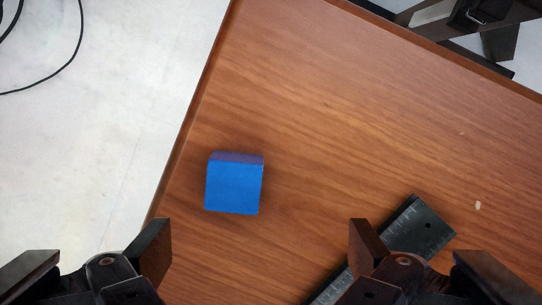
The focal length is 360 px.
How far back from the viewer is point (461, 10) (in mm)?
296

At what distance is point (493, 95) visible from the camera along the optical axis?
0.22 meters

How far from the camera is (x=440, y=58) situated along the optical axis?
213 mm

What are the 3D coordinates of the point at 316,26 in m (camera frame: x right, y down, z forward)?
(0.026, -0.073, 0.207)

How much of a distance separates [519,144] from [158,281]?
22.4cm

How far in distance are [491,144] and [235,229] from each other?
17.0cm

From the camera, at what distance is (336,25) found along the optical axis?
20.7cm

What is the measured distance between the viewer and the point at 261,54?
20.9 cm

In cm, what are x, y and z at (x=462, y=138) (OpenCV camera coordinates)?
(11.9, -0.9, 22.2)

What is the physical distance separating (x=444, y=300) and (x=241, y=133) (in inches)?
5.68

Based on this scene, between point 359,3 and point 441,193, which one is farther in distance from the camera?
point 359,3

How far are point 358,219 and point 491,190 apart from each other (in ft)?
0.43

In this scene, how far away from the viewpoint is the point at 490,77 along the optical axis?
0.22 metres

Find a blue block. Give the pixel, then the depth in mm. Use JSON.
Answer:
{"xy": [239, 188], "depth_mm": 194}

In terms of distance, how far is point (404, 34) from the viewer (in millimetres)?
211

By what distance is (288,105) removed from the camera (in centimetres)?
21.5

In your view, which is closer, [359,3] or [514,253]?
[514,253]

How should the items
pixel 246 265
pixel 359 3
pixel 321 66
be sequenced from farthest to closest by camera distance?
1. pixel 359 3
2. pixel 246 265
3. pixel 321 66
